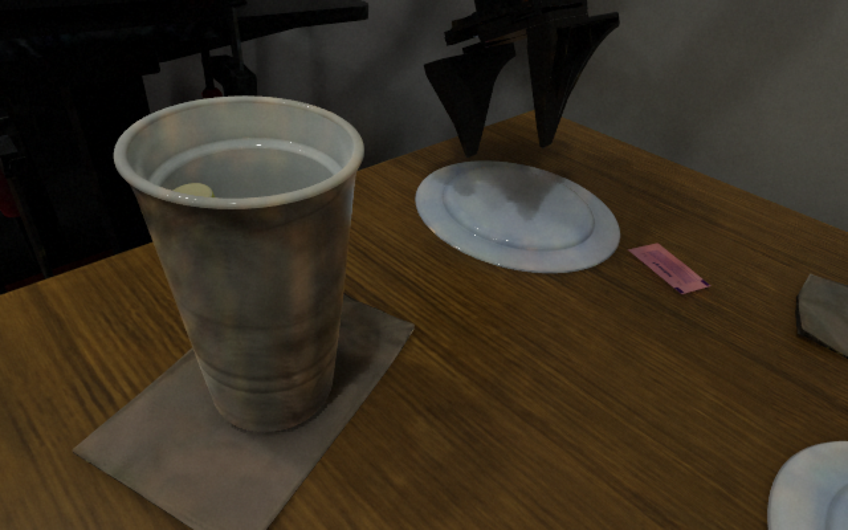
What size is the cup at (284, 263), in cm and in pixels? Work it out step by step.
True size: about 14.4 cm
Edge pixels: (215, 98), (332, 378)
Size in pixels = sqrt((332 - 215)^2 + (378 - 98)^2) = 303 px
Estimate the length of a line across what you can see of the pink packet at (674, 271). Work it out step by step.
True size: about 5.8 cm
Edge pixels: (643, 246), (696, 289)
Size in pixels = sqrt((696 - 643)^2 + (289 - 246)^2) = 68 px
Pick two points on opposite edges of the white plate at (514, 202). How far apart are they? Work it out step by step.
True size: about 18.5 cm
Edge pixels: (416, 196), (619, 237)
Size in pixels = sqrt((619 - 416)^2 + (237 - 196)^2) = 207 px
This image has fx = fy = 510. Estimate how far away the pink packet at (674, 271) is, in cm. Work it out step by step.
Distance from the camera = focal length * true size / size in pixels = 510 * 5.8 / 68 = 43.5 cm
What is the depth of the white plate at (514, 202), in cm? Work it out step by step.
Distance from the camera = focal length * true size / size in pixels = 510 * 18.5 / 207 = 45.6 cm
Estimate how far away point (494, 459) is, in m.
0.266
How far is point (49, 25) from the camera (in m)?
0.413
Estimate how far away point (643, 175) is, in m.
0.562
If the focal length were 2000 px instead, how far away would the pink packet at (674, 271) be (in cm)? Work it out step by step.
Distance from the camera = focal length * true size / size in pixels = 2000 * 5.8 / 68 = 170.6 cm
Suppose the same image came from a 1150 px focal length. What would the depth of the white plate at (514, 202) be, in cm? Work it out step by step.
Distance from the camera = focal length * true size / size in pixels = 1150 * 18.5 / 207 = 102.8 cm
